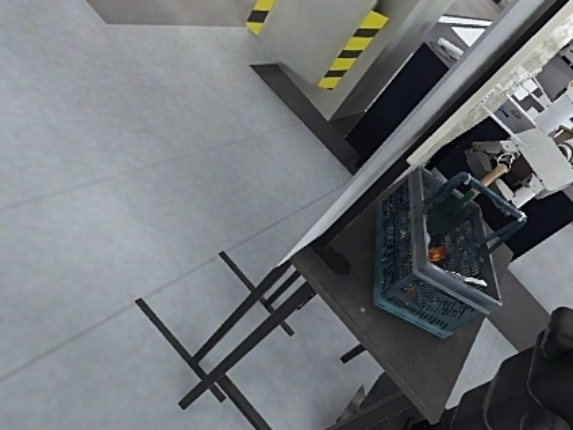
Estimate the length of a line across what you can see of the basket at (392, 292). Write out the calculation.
Physical span ≈ 32.1 cm
Edge pixels: (419, 327), (464, 171)
Apparent span = √((464 - 419)² + (327 - 171)²) = 162 px
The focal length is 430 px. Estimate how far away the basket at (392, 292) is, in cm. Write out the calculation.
Depth = focal length × physical span / apparent span = 430 × 32.1 / 162 = 85.2 cm
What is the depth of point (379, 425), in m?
1.439
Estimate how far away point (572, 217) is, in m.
2.153
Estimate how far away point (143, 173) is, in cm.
177.1
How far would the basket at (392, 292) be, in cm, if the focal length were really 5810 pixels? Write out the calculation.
Depth = focal length × physical span / apparent span = 5810 × 32.1 / 162 = 1151.2 cm
